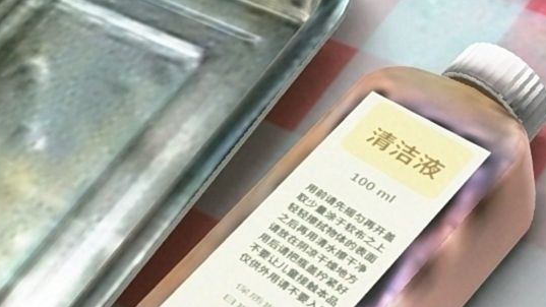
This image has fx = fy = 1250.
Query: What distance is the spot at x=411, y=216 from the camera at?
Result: About 340 mm
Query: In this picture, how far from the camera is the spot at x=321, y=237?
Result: About 343 mm
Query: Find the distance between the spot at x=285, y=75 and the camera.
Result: About 403 mm
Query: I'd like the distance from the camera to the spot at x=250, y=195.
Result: About 358 mm
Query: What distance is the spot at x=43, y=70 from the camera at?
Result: About 464 mm
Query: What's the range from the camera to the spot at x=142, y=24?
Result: About 466 mm
